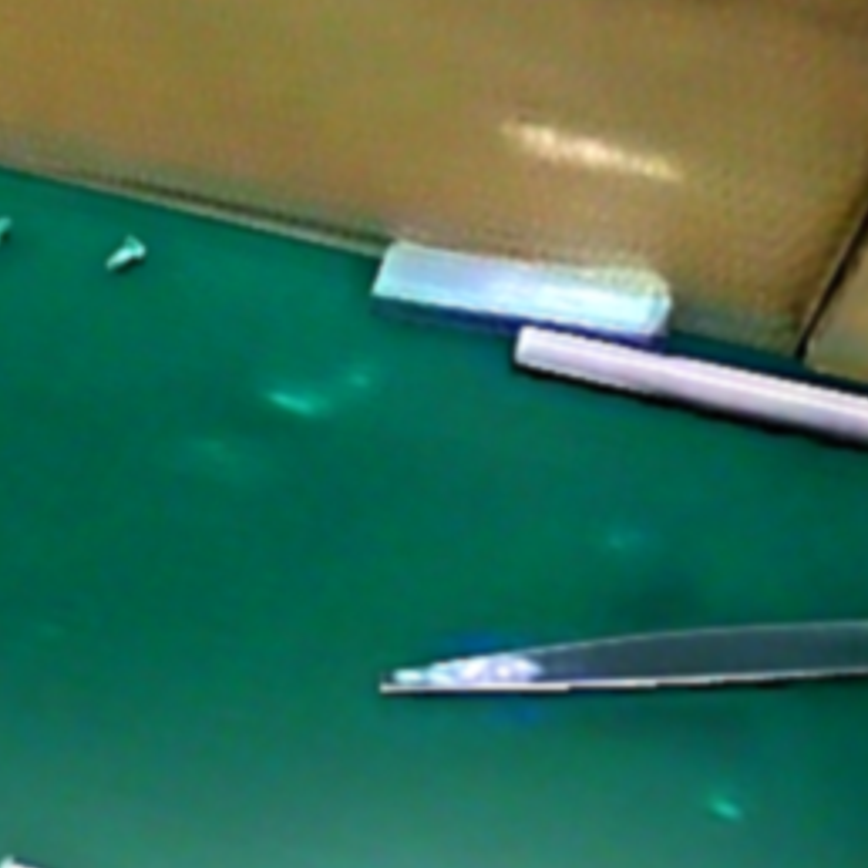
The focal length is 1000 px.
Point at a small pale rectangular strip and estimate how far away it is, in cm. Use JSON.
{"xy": [449, 287], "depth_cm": 17.6}
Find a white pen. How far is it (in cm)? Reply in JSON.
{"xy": [674, 381], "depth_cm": 16.6}
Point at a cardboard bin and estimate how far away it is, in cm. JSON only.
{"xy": [398, 95], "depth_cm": 16.7}
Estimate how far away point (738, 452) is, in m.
0.17
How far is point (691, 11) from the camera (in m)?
0.15
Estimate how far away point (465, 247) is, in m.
0.18
